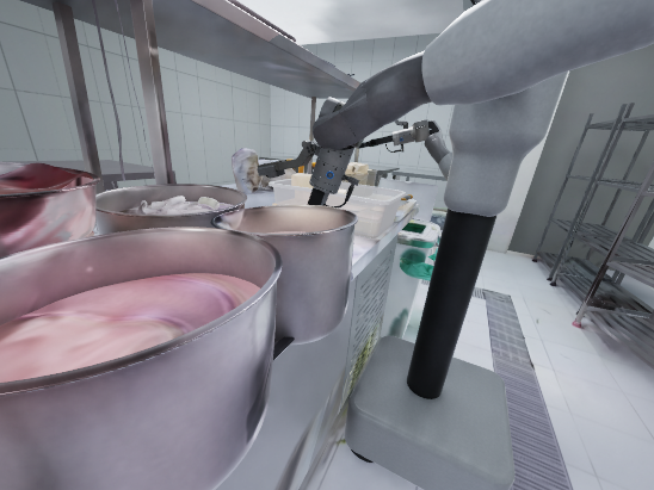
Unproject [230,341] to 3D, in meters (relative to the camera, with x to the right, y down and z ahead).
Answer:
(-0.053, 0.054, 0.150)

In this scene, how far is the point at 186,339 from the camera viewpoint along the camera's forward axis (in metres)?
0.12

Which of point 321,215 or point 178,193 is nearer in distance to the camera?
point 321,215

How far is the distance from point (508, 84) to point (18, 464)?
1.459ft

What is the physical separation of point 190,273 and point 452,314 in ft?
2.58

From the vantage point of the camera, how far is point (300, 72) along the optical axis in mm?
896

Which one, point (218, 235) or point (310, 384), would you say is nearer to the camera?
point (218, 235)

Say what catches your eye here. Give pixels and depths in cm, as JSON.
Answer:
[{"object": "white strips", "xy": [168, 204], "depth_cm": 44.0}, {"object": "plastic bag", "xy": [251, 184], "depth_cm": 122.8}]

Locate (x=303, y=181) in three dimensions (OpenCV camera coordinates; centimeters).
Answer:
(-7.2, -19.4, 87.4)

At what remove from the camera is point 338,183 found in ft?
1.66

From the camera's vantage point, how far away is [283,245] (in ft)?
0.90

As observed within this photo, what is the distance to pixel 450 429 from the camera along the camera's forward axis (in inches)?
33.69

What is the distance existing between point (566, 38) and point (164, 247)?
0.41 meters

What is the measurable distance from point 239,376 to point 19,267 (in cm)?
19.5

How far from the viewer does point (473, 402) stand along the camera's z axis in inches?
37.82

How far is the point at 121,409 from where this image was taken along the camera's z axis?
12.0 cm

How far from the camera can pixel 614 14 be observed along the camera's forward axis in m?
0.22

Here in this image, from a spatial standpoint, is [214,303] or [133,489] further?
[214,303]
